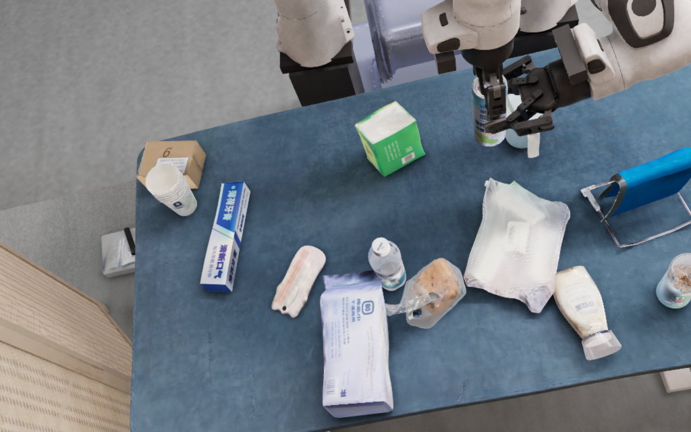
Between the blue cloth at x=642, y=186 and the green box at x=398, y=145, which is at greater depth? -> the green box
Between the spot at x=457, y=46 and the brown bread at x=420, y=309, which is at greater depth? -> the brown bread at x=420, y=309
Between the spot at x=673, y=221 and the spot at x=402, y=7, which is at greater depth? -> the spot at x=402, y=7
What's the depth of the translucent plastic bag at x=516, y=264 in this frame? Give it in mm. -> 1190 mm
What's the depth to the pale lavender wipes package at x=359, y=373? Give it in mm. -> 1100 mm
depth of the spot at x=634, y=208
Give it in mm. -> 1196 mm
